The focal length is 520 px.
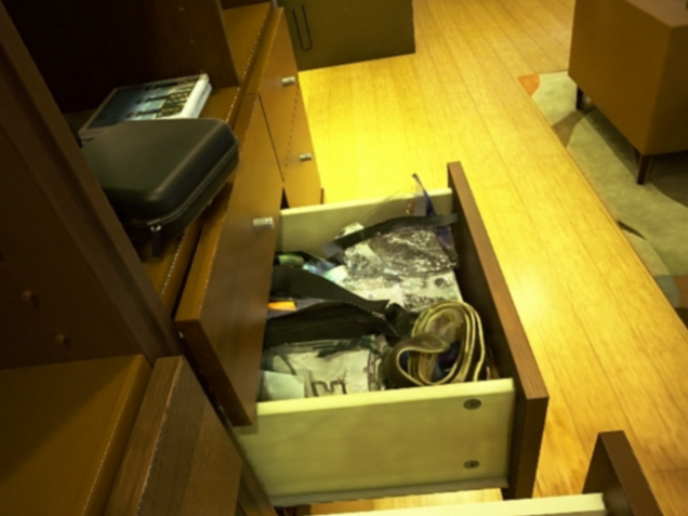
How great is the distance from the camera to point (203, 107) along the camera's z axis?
0.539 m

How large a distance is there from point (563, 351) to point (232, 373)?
1.400 m

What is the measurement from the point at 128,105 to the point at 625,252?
1769mm

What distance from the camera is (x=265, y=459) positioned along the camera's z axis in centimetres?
47.2

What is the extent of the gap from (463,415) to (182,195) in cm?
28.3

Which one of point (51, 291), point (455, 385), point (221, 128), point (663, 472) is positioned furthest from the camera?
point (663, 472)

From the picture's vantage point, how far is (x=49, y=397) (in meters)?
0.270

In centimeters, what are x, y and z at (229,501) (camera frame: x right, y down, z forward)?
(-7.4, 15.9, 33.9)

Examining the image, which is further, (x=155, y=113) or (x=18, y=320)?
(x=155, y=113)

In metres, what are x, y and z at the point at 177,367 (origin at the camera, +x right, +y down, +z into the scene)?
(-0.093, 0.061, 0.289)

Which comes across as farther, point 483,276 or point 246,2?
point 246,2

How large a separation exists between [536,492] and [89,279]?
128.2 cm

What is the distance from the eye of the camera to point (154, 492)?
0.244 metres

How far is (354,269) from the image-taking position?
607 millimetres

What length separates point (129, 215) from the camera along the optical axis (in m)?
0.342

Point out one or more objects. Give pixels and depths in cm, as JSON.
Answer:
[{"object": "brown coiled belt", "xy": [447, 323], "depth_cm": 53.3}, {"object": "drawer", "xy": [280, 89], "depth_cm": 72.8}]

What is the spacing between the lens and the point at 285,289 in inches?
21.51

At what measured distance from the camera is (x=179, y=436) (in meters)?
0.277
